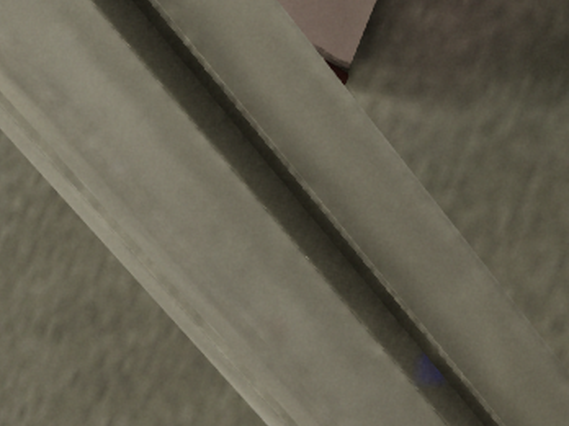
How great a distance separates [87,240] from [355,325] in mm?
728

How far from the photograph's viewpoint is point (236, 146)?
1.854 feet

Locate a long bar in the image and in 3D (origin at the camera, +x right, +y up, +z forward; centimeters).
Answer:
(161, 38), at (-2.1, 2.9, 54.9)

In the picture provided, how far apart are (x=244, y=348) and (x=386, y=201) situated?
0.036 metres

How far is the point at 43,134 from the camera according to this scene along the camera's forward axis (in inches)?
21.46

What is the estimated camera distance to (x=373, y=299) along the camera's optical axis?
0.595 metres

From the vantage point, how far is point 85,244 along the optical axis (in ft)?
4.270

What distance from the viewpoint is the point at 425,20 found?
121.3 centimetres

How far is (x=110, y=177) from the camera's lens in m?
0.540

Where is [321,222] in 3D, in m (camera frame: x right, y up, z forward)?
(0.007, -0.002, 0.581)

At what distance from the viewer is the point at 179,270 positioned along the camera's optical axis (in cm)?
55.8

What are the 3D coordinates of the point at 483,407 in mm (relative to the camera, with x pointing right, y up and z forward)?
(37, -36, 616)

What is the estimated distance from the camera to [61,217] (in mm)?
1318
